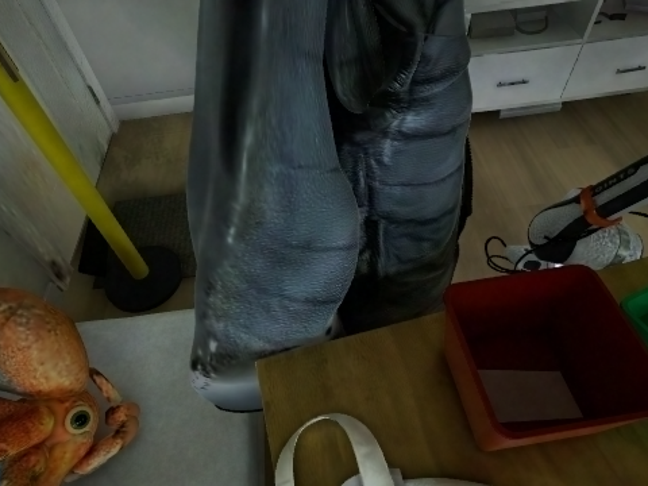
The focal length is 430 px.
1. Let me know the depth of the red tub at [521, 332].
17.5 inches, roughly.
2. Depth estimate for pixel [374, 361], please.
That's 17.2 inches.
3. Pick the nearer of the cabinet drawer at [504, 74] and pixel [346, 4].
Closer: pixel [346, 4]
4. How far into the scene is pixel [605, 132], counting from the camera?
Approximately 80.5 inches.
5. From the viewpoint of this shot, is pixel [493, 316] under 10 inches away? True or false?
false
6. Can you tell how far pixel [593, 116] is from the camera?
I'd estimate 83.6 inches.
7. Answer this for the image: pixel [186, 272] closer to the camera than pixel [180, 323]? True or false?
false
